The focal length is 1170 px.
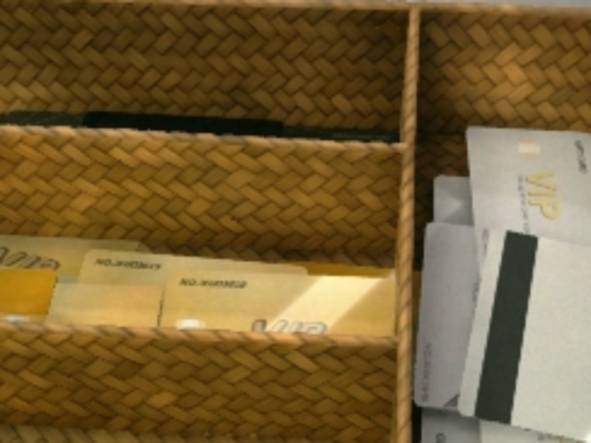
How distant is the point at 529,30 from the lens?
0.470 meters

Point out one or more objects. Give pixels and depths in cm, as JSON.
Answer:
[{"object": "gold card", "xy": [98, 265], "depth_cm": 45.2}, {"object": "silver card", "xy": [439, 332], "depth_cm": 42.3}, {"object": "white card", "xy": [560, 354], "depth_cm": 41.5}]

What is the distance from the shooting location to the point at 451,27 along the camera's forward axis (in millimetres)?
472

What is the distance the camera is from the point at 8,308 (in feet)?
1.432

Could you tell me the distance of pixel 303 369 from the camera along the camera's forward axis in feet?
1.211

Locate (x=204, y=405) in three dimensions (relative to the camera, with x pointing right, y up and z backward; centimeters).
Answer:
(-3.0, -6.1, -38.9)

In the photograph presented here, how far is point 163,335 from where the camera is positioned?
362 millimetres

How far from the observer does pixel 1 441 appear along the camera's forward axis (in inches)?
16.01

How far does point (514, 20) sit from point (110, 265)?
0.187 metres

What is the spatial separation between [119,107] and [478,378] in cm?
20.1

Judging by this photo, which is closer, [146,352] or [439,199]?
[146,352]

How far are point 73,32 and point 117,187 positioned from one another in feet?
0.278

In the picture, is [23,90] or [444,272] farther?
[23,90]

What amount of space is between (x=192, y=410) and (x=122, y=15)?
174mm

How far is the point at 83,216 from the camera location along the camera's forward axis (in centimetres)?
45.3

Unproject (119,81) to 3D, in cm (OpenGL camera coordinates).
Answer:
(-7.4, 5.9, -49.9)

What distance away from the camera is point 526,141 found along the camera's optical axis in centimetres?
49.0

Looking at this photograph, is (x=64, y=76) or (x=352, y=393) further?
(x=64, y=76)
